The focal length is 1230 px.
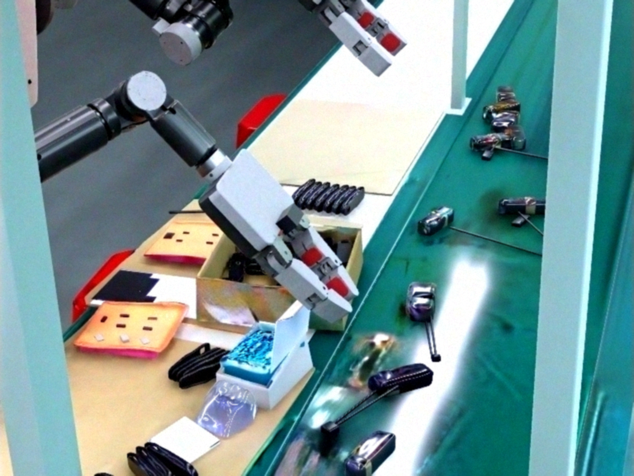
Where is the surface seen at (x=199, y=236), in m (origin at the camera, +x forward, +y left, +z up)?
(2.317, 0.221, 0.002)

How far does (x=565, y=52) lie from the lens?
0.79 metres

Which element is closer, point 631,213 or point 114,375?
point 114,375

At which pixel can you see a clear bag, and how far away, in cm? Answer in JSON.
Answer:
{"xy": [239, 409], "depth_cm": 178.3}

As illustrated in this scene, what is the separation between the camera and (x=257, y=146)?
2738mm

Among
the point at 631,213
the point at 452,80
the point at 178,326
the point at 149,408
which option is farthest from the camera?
the point at 452,80

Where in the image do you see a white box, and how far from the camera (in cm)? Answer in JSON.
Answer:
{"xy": [286, 343], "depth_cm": 184.2}

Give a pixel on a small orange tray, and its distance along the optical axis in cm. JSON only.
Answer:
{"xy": [111, 316], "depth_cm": 205.8}

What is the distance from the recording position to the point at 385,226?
2.38 meters

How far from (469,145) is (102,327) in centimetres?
106.6

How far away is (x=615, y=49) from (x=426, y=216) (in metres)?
1.22

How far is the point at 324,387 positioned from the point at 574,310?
1.07 m

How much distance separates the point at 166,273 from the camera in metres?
2.23

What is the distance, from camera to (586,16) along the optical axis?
77.3cm

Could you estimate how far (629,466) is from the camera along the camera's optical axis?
5.607 feet

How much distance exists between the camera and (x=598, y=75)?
788 millimetres

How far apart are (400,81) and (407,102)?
0.15 m

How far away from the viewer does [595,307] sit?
2097 millimetres

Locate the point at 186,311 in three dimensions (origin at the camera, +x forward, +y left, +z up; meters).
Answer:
(2.065, 0.219, -0.123)

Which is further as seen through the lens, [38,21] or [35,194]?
[38,21]
